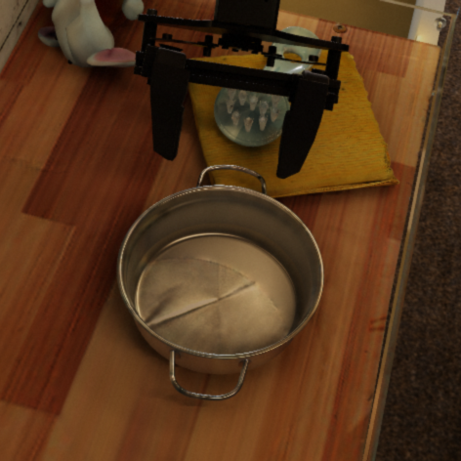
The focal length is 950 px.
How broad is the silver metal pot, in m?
0.097 meters

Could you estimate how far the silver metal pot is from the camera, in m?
0.482 meters

